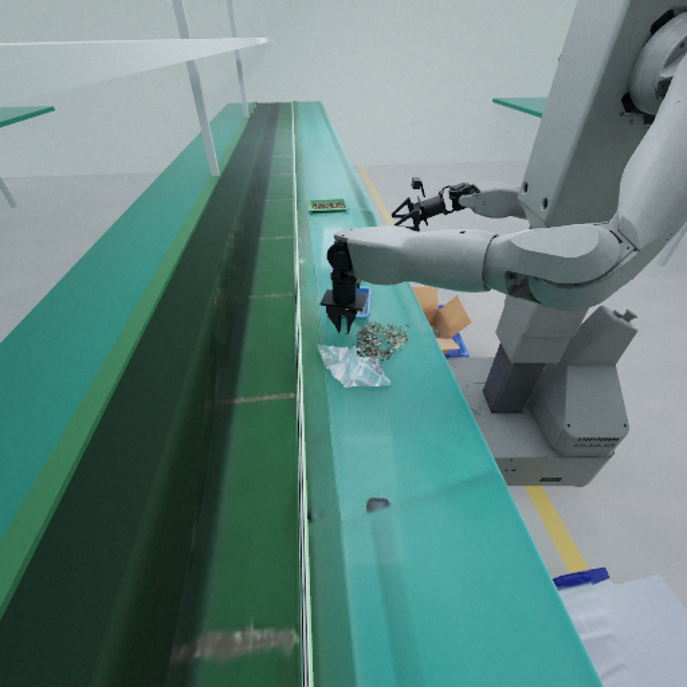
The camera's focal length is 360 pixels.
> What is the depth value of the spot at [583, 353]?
1193 millimetres
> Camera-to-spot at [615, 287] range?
511 millimetres
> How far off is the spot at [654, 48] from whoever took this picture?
636 millimetres
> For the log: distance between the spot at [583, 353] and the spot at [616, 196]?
546 millimetres
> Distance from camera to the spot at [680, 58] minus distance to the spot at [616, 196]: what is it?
-202 millimetres
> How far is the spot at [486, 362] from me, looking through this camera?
1572 millimetres
